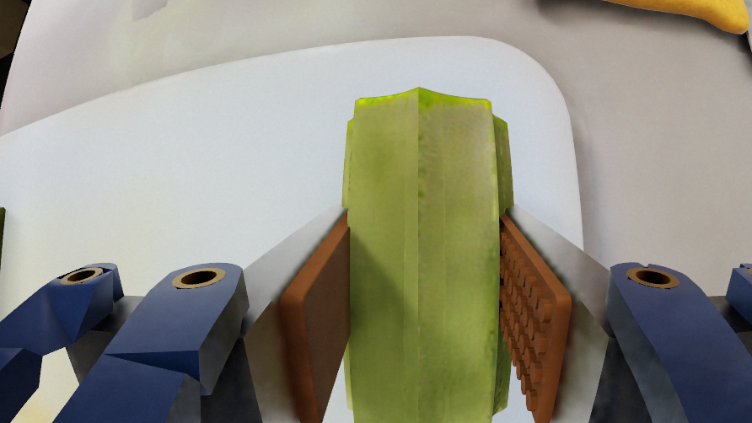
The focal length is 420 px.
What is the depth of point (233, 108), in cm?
13.8
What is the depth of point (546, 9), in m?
0.167
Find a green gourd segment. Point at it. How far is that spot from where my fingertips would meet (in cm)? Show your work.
Where the fingertips would meet: at (425, 249), depth: about 10.1 cm
Green gourd segment: at (432, 270), depth: about 7.8 cm
Forward = object depth - fingertip depth = 7.8 - 10.1 = -2.3 cm
Right of the fingertips: about 0.1 cm
Down from the fingertips: about 0.5 cm
Distance = sqrt(forward^2 + right^2 + down^2) = sqrt((-2.3)^2 + 0.1^2 + 0.5^2) = 2.4 cm
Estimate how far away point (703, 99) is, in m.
0.165
